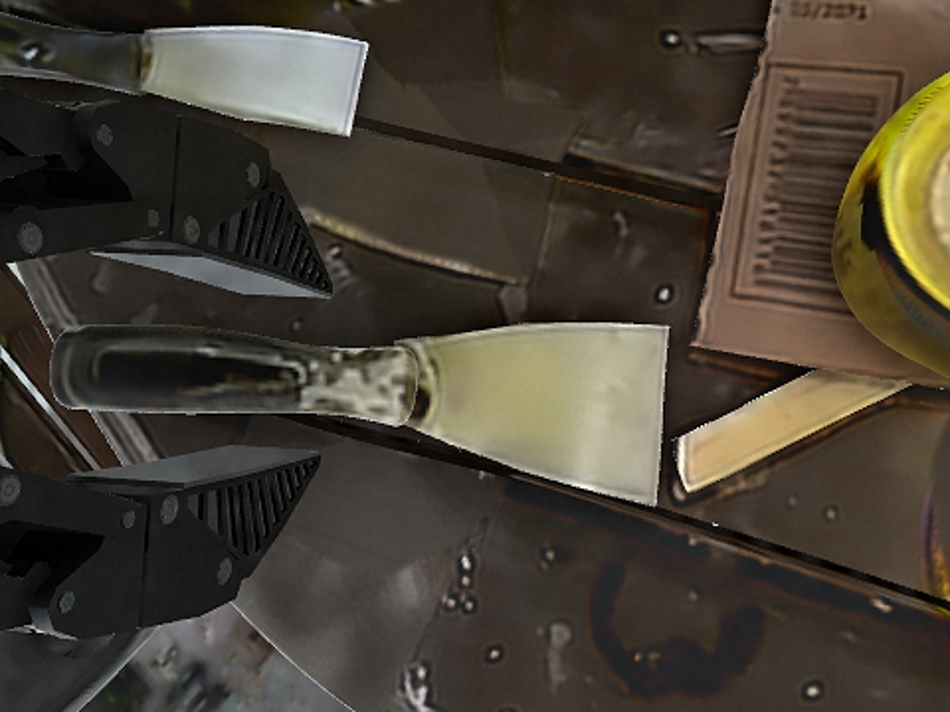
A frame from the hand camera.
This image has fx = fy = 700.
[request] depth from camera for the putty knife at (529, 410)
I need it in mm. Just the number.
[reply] 217
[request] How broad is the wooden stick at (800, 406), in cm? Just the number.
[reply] 1.6
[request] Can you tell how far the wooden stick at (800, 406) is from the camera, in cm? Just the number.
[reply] 21.4
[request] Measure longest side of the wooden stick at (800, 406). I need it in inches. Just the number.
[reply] 2.5
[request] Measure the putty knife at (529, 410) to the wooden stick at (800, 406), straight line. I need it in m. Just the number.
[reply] 0.083
